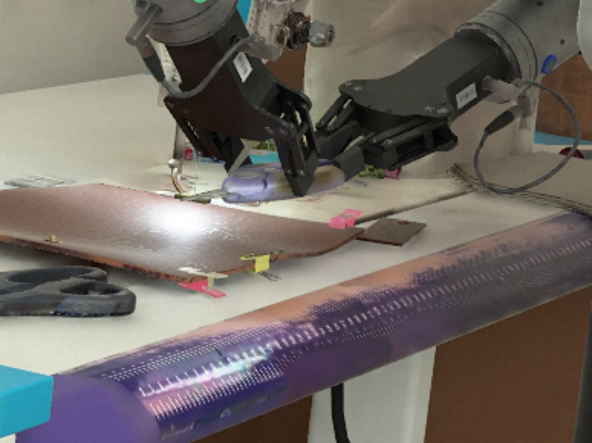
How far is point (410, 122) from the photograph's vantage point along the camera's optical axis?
1916 mm

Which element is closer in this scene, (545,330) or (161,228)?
(161,228)

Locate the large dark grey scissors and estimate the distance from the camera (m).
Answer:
[13,298], 1.620 m

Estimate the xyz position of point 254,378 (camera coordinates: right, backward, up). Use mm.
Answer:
(-22, -1629, -82)

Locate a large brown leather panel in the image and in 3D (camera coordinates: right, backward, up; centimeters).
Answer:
(138, 237), at (-9.4, -185.3, -1.0)

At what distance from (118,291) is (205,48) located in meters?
0.167

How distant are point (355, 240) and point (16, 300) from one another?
39.0cm

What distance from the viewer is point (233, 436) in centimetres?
271.3

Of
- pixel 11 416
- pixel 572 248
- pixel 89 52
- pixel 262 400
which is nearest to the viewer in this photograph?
pixel 11 416

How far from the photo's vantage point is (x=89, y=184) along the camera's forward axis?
2015 mm

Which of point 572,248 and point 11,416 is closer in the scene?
point 11,416

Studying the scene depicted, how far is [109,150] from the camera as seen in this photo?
2204mm

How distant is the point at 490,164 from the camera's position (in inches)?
89.51

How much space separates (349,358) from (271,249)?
139 mm

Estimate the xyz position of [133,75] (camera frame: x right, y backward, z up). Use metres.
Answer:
(-0.136, -2.611, 0.122)

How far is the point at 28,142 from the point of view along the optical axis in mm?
2195

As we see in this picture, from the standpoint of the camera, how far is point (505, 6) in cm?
199.5

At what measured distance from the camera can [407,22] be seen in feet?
7.177

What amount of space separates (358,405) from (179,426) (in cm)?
97.0
